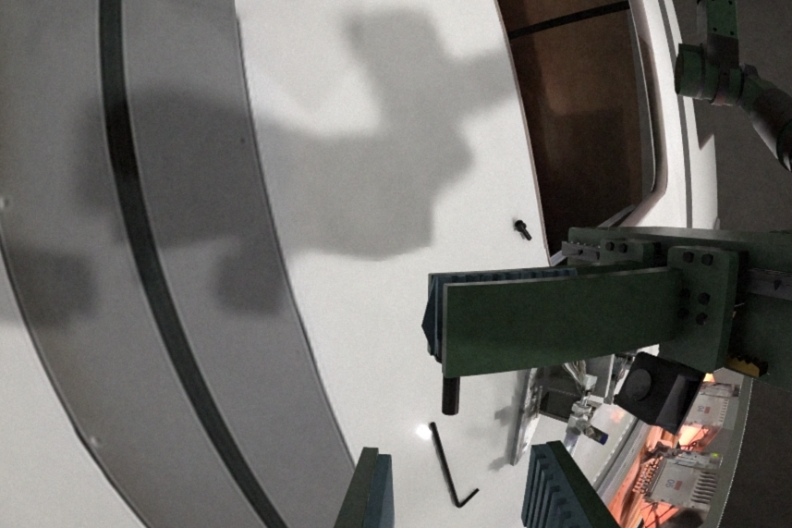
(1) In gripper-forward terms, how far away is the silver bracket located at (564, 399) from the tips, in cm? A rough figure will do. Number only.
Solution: 27
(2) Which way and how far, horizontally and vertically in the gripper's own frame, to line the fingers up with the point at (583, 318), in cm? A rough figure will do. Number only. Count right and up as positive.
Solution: (3, 4)
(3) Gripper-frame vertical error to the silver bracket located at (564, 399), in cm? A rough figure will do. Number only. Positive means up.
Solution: -12
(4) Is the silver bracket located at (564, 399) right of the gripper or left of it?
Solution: right
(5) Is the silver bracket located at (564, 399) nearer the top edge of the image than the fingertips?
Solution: Yes.
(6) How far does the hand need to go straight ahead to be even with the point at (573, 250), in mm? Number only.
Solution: 112
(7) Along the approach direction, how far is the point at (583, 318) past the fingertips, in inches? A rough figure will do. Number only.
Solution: 1
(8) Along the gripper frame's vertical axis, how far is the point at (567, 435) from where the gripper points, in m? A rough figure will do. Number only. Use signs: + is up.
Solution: -0.15
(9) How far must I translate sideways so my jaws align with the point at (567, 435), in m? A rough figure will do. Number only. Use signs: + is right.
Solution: 0.13
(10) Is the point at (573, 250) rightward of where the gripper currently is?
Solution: Yes.
